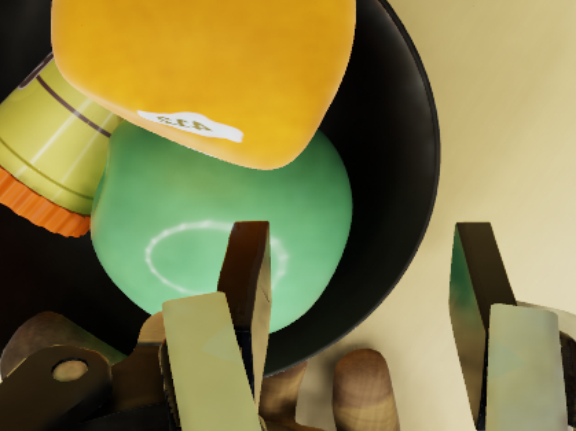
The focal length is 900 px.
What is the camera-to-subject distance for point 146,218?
250 mm

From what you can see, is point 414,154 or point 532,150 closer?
point 414,154

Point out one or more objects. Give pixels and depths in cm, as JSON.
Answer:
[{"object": "orange fruit", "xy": [228, 22], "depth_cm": 18.1}]

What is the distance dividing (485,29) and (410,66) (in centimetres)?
6.5

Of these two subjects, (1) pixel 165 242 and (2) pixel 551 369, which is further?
(1) pixel 165 242

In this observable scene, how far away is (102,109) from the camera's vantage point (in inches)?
10.64

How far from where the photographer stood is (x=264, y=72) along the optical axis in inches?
7.29

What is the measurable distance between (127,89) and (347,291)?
0.129 metres

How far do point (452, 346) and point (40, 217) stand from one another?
0.187 metres

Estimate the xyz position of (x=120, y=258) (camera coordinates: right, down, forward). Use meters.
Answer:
(-0.047, 0.012, 0.257)

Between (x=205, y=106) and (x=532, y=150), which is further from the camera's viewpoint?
(x=532, y=150)

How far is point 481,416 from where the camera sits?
0.496 feet

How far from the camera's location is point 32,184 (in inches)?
10.67

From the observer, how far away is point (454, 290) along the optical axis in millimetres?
175

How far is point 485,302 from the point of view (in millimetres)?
150

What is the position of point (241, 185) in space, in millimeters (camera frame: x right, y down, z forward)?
(-13, -8, 251)

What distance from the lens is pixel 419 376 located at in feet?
1.276

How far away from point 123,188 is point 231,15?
8.8cm
